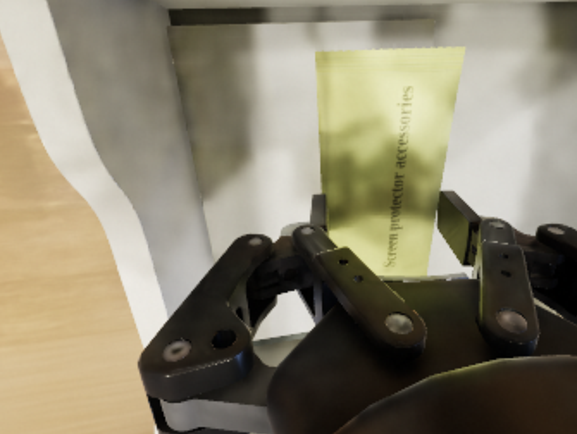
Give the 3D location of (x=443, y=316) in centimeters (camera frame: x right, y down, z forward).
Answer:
(4.0, 2.5, 8.1)

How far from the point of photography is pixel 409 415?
4.0cm

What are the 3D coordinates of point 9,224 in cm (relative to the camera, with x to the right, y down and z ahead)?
(-46.3, 0.7, 65.3)

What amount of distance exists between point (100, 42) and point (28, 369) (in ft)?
2.830

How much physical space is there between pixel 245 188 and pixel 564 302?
0.209 meters

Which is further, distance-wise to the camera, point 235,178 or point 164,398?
point 235,178

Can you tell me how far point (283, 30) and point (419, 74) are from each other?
122mm

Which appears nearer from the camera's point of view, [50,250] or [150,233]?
[150,233]

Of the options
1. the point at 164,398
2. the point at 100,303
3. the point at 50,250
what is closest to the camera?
the point at 164,398

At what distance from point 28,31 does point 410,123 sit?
0.139m

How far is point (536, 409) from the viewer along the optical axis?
0.033 meters

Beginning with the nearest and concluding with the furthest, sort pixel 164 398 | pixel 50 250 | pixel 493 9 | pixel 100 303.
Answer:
pixel 164 398 < pixel 493 9 < pixel 50 250 < pixel 100 303

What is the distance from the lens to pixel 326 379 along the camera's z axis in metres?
0.070

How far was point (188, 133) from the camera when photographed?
24.4 centimetres

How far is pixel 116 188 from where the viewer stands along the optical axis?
14.8 centimetres

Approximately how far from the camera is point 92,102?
0.432ft

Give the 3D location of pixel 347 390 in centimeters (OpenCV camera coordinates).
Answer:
(1.3, 3.4, 6.7)

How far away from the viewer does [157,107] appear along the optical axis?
0.197 metres

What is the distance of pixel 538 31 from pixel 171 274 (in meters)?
0.327

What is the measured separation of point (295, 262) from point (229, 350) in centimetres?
4.8

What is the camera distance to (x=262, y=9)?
9.01 inches

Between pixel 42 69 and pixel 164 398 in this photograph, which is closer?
pixel 164 398

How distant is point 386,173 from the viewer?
152 millimetres
